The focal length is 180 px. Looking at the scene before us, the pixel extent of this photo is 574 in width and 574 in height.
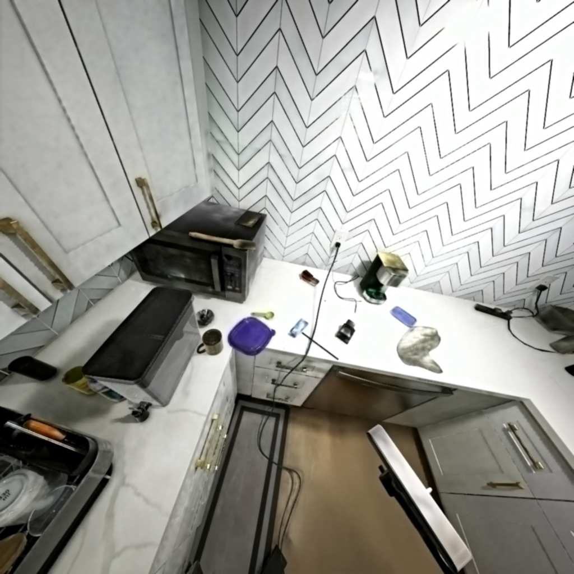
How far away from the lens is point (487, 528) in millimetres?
892

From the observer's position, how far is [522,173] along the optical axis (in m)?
0.812

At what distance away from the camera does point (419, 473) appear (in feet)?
4.244

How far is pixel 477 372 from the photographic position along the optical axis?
0.878 meters

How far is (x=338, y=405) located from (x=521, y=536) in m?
0.850

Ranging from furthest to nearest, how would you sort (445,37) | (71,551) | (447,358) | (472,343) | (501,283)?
1. (501,283)
2. (472,343)
3. (447,358)
4. (445,37)
5. (71,551)

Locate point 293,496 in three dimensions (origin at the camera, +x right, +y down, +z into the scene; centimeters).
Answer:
(4.0, 129.2, 111.6)

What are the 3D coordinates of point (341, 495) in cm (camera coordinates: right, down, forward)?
(34.4, 132.9, 115.1)

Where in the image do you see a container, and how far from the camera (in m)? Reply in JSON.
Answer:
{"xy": [177, 342], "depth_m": 0.567}

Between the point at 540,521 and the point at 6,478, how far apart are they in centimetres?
172.9

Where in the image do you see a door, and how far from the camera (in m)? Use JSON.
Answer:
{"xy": [133, 66], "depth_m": 0.451}

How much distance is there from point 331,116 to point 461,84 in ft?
1.530

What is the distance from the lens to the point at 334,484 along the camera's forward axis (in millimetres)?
1184

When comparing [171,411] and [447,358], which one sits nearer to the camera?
[171,411]

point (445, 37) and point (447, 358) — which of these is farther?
point (447, 358)

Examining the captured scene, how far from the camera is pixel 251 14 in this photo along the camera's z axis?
61.7cm

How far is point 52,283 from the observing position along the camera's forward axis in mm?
375

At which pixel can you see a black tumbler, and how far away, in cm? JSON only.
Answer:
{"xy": [39, 374], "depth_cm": 55.3}

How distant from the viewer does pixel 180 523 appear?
21.78 inches

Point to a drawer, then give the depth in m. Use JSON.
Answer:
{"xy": [294, 399], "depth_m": 1.269}

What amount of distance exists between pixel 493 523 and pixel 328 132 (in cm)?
200.8
